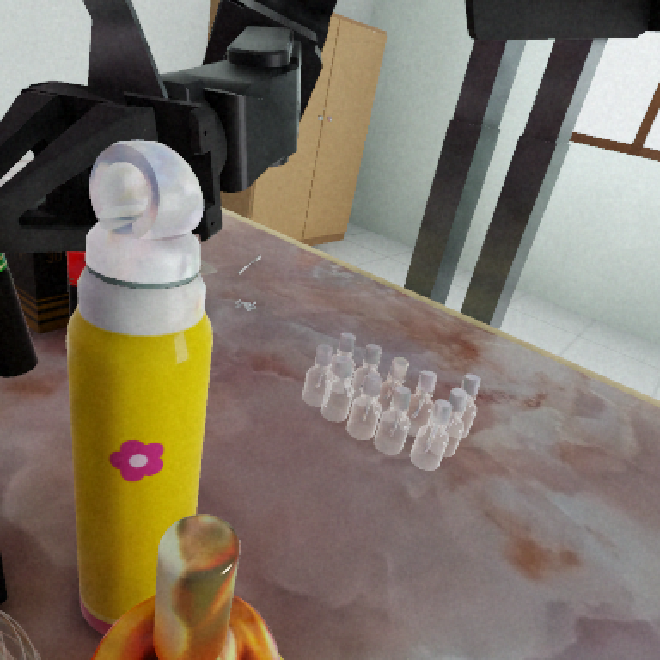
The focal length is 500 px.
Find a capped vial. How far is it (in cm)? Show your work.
Location: (358, 420)
Endpoints: (358, 439), (374, 374)
Apparent size = √((374 − 358)² + (439 − 374)²) = 67 px
Actual size ≈ 5.0 cm
Distance = focal length × actual size / apparent size = 500 × 5.0 / 67 = 37.3 cm
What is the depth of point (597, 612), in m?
0.270
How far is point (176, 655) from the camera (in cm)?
11.3
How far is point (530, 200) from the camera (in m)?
0.627
